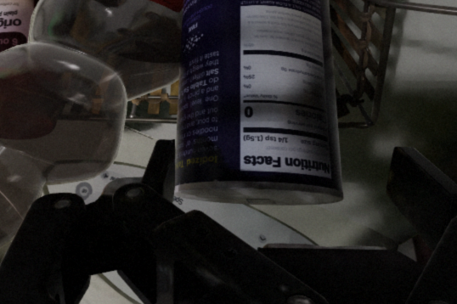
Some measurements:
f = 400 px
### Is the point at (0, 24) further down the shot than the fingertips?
no

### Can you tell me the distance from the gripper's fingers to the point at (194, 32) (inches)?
roughly 3.0 inches

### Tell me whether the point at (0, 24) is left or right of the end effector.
left

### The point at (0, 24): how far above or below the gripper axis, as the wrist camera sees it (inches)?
1.6 inches up

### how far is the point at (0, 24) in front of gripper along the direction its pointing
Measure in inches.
roughly 3.7 inches

